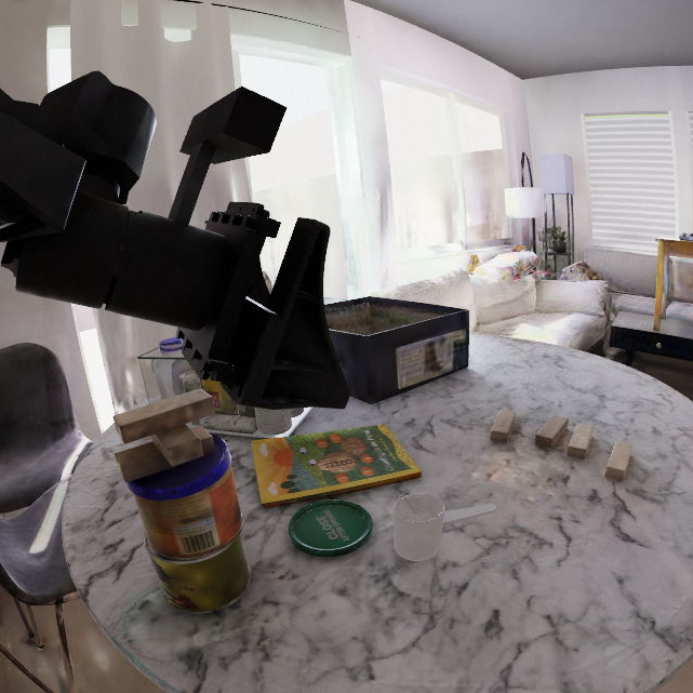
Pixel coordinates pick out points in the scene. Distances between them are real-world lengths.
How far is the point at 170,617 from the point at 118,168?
34.5 cm

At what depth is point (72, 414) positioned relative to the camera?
54.01 inches

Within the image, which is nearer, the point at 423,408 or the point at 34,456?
the point at 423,408

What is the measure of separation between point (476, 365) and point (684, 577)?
62.5 cm

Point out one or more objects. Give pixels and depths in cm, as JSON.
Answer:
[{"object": "measuring spoon", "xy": [413, 527], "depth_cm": 36.4}, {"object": "can", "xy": [192, 535], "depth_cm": 30.0}, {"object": "chair", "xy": [31, 560], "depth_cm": 72.9}, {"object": "green lid", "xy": [321, 530], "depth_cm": 42.6}]

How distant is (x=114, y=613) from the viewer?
0.31m

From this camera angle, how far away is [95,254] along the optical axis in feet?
0.60

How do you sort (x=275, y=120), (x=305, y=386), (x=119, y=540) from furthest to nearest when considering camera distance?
(x=119, y=540)
(x=305, y=386)
(x=275, y=120)

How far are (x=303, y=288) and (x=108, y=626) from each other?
328 mm

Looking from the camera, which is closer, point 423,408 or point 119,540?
point 119,540

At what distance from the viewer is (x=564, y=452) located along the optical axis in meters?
0.54

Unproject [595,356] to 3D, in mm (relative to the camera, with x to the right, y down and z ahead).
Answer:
(555, 15, 900)

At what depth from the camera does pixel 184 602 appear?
316 millimetres

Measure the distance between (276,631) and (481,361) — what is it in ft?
2.39

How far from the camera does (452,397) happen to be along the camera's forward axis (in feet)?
2.45

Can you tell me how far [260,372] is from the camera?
0.22 m

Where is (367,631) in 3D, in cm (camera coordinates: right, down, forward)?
(2.1, 22.1, 30.1)

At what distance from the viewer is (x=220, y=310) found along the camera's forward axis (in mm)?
220
